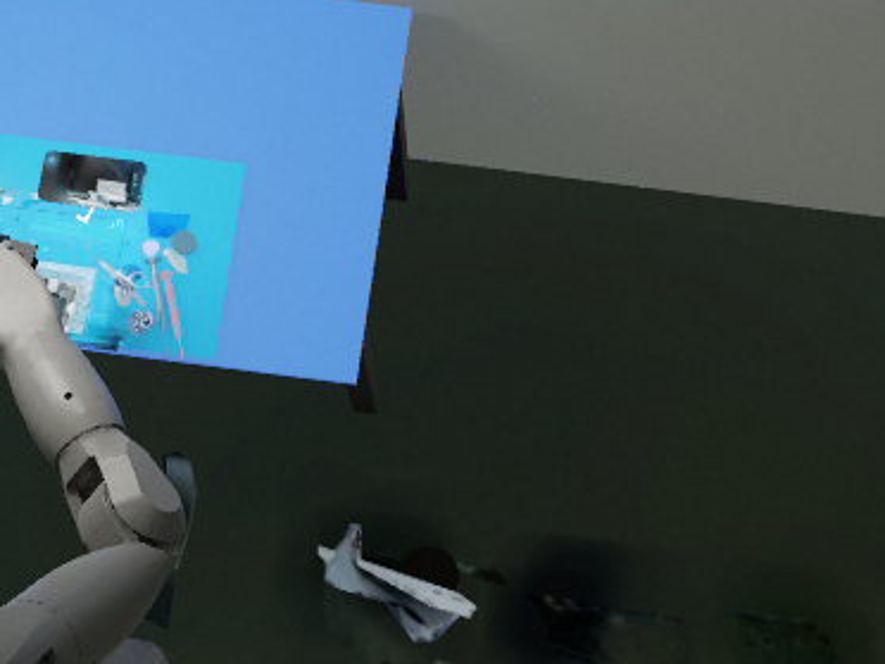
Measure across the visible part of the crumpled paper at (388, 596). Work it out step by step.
Real span ≈ 21.4 cm
Endpoints: (335, 548), (436, 639)
Apparent span = √((436 - 335)² + (639 - 548)²) = 136 px
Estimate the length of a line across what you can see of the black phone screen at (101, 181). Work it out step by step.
Real span ≈ 14.7 cm
Endpoints: (40, 174), (144, 187)
Apparent span = √((144 - 40)² + (187 - 174)²) = 105 px
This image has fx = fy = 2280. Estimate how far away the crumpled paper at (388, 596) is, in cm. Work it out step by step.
Depth = focal length · real span / apparent span = 2280 · 21.4 / 136 = 358.8 cm
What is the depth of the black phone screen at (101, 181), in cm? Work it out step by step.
Depth = focal length · real span / apparent span = 2280 · 14.7 / 105 = 319.2 cm
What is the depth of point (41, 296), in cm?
282.5
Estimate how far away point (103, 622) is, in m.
2.477
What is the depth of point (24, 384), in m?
2.767
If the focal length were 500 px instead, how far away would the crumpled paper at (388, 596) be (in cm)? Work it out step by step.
Depth = focal length · real span / apparent span = 500 · 21.4 / 136 = 78.7 cm
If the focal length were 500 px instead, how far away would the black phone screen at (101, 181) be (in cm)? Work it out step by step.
Depth = focal length · real span / apparent span = 500 · 14.7 / 105 = 70.0 cm
